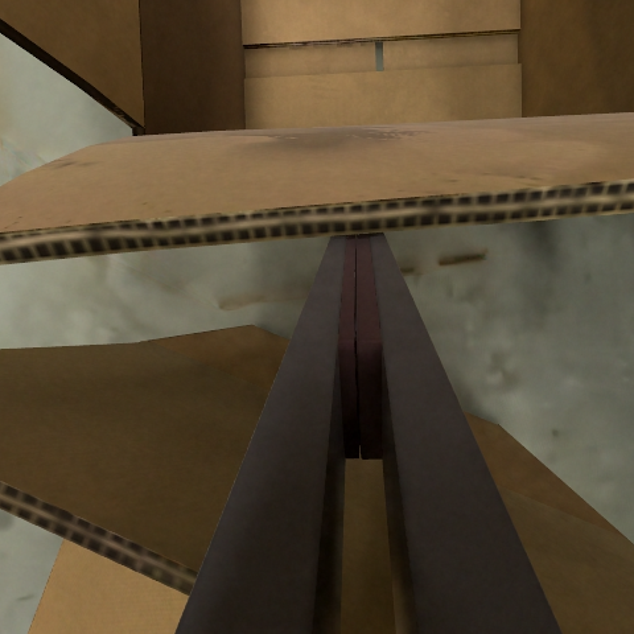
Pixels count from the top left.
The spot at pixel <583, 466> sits 41.7 centimetres from the camera.
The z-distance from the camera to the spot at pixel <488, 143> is 12.3 centimetres.
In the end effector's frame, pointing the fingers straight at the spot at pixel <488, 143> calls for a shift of 4.1 centimetres right and 2.8 centimetres up.
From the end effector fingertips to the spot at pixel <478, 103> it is 38.9 centimetres.
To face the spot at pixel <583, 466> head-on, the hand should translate 25.0 centimetres right and 29.9 centimetres down.
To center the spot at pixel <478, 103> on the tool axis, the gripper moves 12.7 centimetres right and 5.6 centimetres up.
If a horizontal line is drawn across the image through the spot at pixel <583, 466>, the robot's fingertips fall above it.
